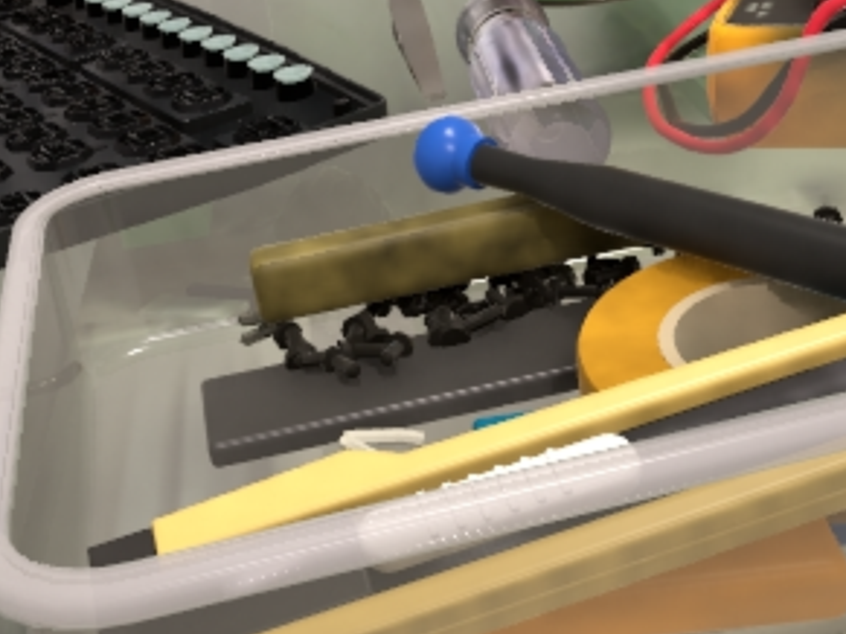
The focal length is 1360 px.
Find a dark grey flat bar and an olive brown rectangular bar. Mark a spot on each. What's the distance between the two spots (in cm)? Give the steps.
Dark grey flat bar: pixel (234, 414), depth ≈ 20.3 cm
Olive brown rectangular bar: pixel (423, 254), depth ≈ 22.1 cm
Gap across the image ≈ 3.8 cm
Depth gap = 22.1 − 20.3 = 1.8 cm
Straight-line distance = √(gap across the image² + depth gap²) = √(3.8² + 1.8²) = 4.2 cm
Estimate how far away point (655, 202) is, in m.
0.20
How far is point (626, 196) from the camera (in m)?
0.20
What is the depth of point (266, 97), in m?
0.35
